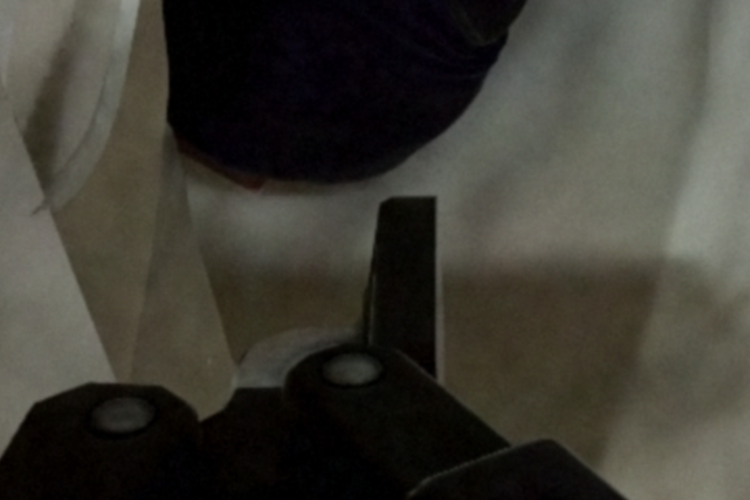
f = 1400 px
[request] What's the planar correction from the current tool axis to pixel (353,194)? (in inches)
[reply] Left: 2.7 inches; down: 3.7 inches
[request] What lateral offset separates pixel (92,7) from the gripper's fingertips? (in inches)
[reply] Left: 3.0 inches
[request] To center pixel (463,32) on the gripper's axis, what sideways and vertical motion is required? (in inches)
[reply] Left: 1.3 inches; down: 0.9 inches
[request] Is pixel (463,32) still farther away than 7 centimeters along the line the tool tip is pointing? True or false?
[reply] True
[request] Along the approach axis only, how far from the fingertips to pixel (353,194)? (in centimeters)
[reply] ~23.4 centimeters
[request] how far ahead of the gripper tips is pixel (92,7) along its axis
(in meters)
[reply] ~0.008 meters
